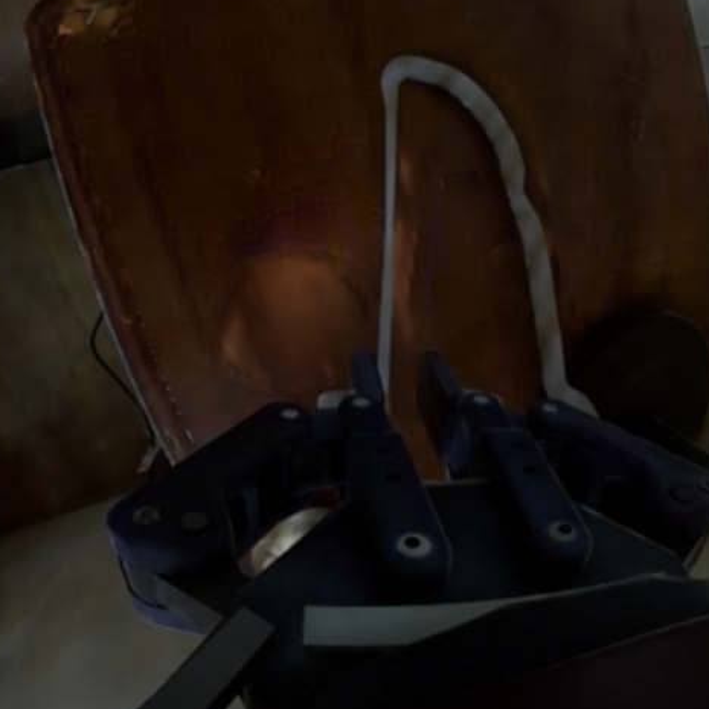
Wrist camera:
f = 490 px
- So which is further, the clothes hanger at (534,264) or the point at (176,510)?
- the clothes hanger at (534,264)
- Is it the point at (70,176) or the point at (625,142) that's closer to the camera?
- the point at (70,176)
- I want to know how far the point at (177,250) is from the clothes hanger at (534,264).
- 16 centimetres
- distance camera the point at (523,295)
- 24 centimetres
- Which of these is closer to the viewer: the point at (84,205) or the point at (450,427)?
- the point at (450,427)
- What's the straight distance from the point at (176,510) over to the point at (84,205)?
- 16 centimetres
